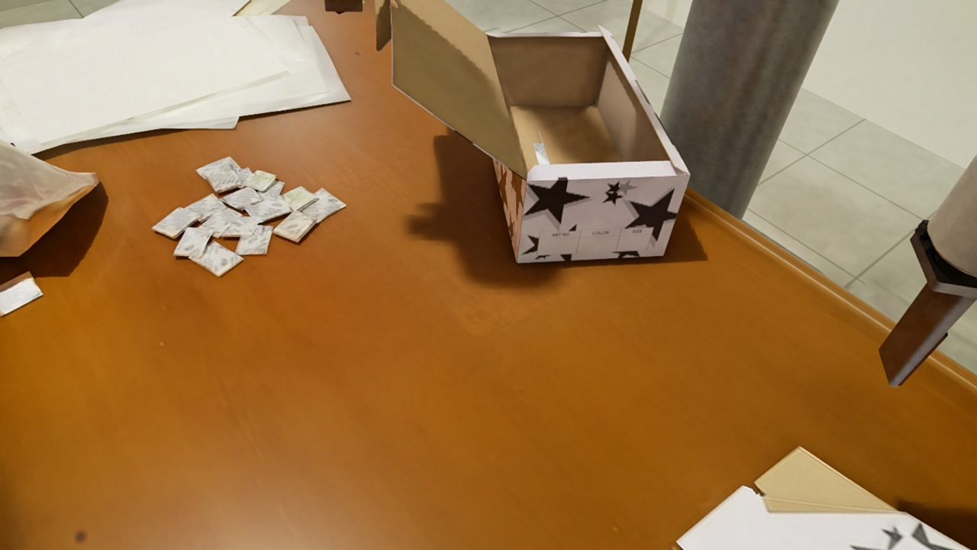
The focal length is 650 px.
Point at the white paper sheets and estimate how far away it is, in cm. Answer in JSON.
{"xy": [170, 61], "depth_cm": 81.7}
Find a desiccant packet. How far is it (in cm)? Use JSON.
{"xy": [209, 257], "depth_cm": 60.8}
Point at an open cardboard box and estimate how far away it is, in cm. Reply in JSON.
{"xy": [548, 209], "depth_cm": 58.0}
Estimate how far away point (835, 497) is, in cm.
46.5
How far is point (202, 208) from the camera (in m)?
0.653
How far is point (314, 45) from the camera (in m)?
0.894
